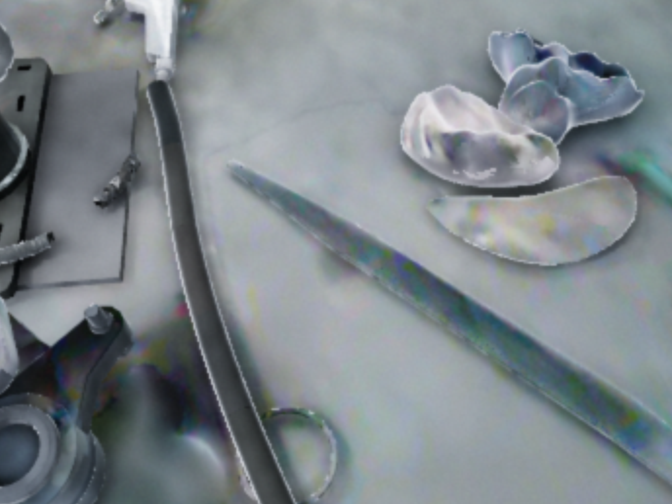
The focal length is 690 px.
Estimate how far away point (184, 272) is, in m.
0.434
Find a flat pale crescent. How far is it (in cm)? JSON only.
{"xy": [598, 213], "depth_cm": 44.8}
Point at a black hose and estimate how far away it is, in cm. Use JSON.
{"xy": [190, 252], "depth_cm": 43.9}
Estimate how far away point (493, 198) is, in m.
0.454
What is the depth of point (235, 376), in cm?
39.6
